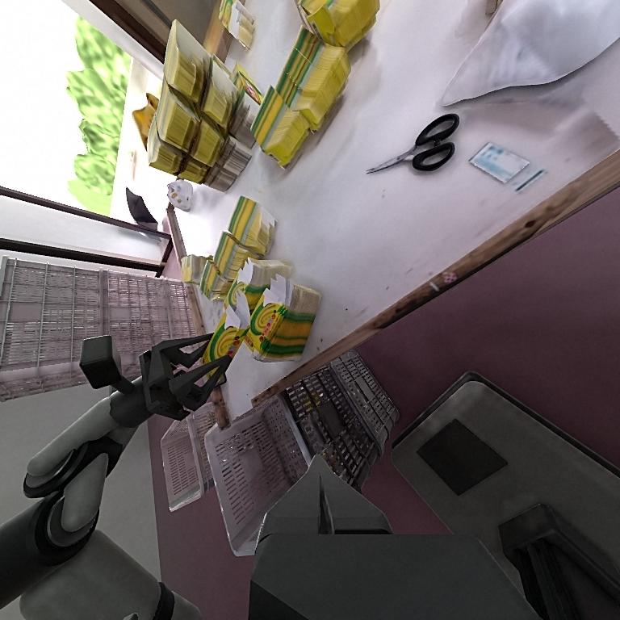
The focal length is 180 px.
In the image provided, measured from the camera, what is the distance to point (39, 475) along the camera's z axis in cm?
19.0

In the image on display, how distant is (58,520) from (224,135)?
2.743ft

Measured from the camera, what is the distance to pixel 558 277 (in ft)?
1.99

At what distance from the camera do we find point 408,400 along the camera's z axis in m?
0.87

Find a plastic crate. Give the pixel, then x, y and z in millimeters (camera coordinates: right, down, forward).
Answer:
(332, 416), at (75, 360, 620)

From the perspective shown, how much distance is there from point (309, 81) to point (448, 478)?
1.14m

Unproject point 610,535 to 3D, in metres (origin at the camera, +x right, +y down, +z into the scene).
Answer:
(0.706, 0.530, 0.429)

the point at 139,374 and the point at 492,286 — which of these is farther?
the point at 139,374

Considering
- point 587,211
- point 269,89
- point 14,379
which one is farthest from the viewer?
point 14,379

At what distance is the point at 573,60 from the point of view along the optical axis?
193 mm

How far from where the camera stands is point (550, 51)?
195 mm

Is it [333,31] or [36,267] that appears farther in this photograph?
[36,267]

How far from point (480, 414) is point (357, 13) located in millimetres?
981

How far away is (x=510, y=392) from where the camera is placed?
2.194ft

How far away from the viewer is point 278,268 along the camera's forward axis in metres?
0.44

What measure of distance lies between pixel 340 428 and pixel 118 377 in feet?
1.98

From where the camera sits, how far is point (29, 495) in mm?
184

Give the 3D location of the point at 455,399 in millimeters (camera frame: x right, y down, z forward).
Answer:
(496, 304, 622)
